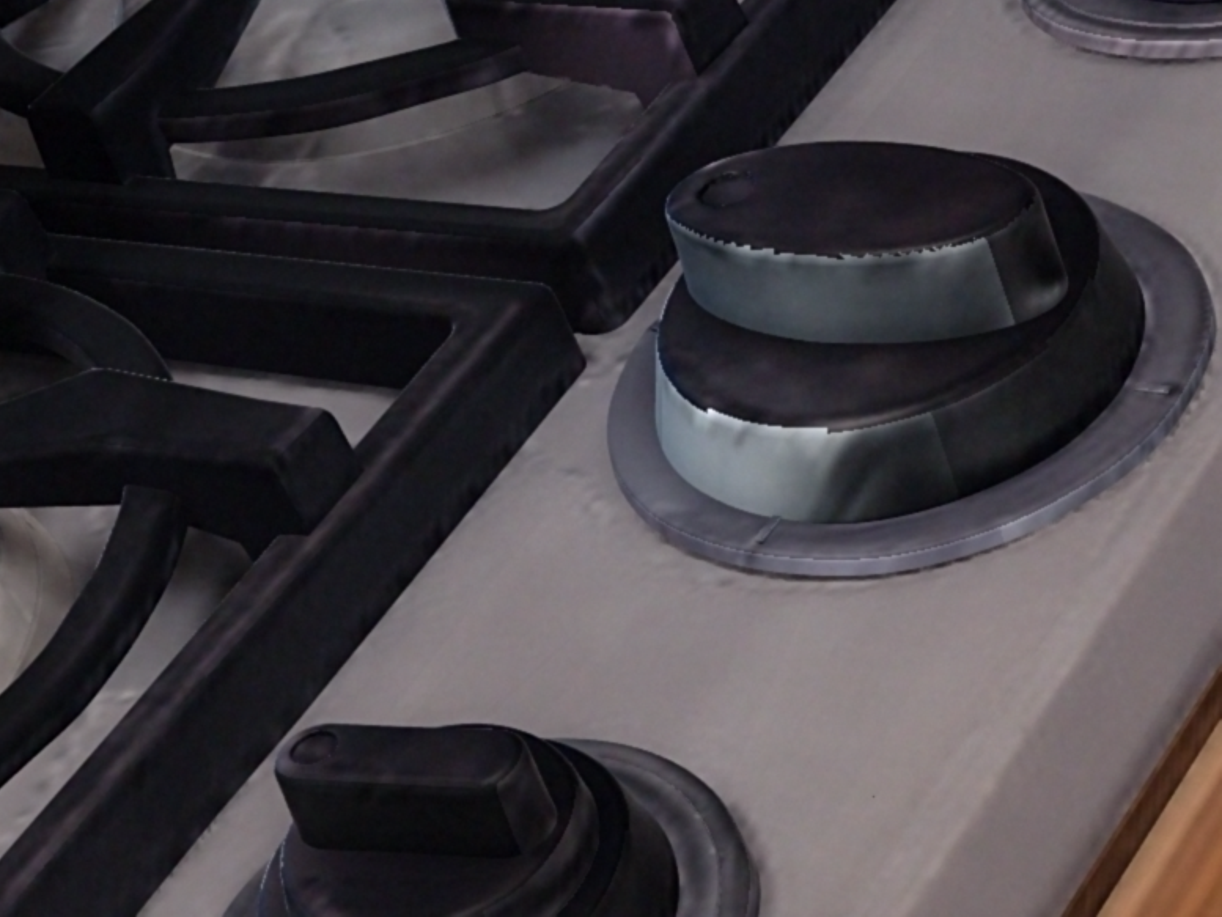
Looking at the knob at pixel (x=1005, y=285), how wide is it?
0.046 metres
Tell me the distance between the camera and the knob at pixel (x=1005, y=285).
0.394 metres
